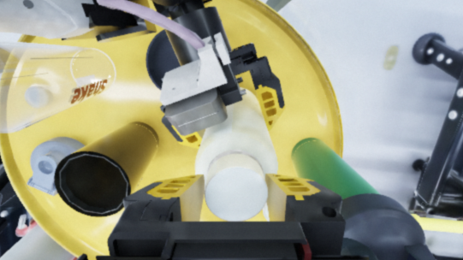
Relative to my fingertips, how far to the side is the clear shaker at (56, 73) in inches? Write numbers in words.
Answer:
seven inches to the left
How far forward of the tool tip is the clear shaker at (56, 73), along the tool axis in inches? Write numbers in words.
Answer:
three inches
